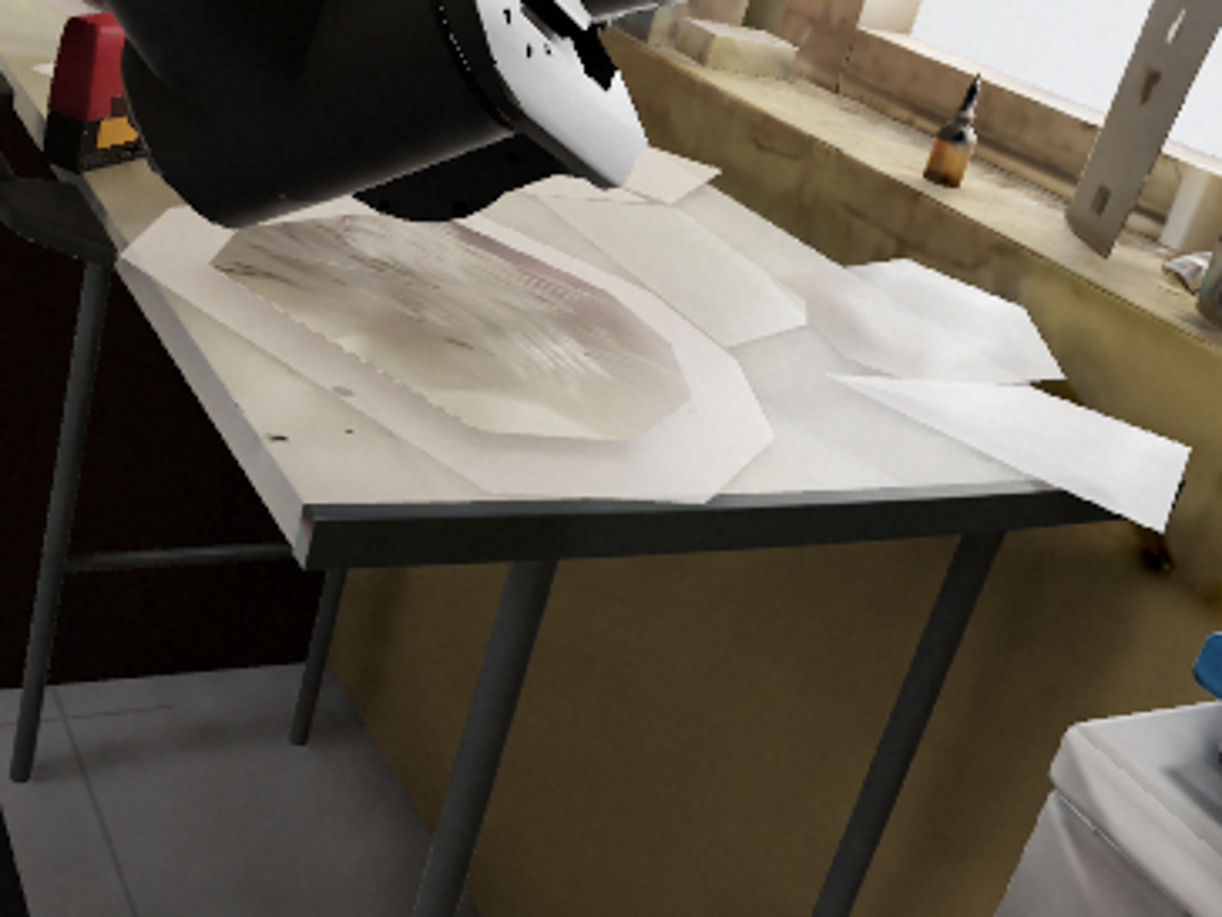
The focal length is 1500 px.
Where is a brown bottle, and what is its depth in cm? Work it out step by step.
Pixel: (955, 162)
Opposite edges: (940, 184), (978, 70)
Span in pixels = sqrt((978 - 940)^2 + (184 - 70)^2) = 120 px
Physical span ≈ 9.0 cm
Distance = focal length * physical span / span in pixels = 1500 * 9.0 / 120 = 112.5 cm
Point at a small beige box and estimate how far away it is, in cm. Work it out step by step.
Pixel: (733, 45)
Opposite edges: (678, 39), (794, 60)
Span in pixels = sqrt((794 - 678)^2 + (60 - 39)^2) = 118 px
Physical span ≈ 11.2 cm
Distance = focal length * physical span / span in pixels = 1500 * 11.2 / 118 = 142.4 cm
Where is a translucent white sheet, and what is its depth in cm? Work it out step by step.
Pixel: (867, 327)
Opposite edges: (776, 276), (1060, 371)
Span in pixels = sqrt((1060 - 776)^2 + (371 - 276)^2) = 299 px
Physical span ≈ 19.1 cm
Distance = focal length * physical span / span in pixels = 1500 * 19.1 / 299 = 95.8 cm
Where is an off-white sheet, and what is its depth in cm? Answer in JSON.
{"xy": [669, 243], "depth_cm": 103.9}
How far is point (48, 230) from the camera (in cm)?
82.9
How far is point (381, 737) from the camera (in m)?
1.84
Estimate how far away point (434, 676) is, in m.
1.73
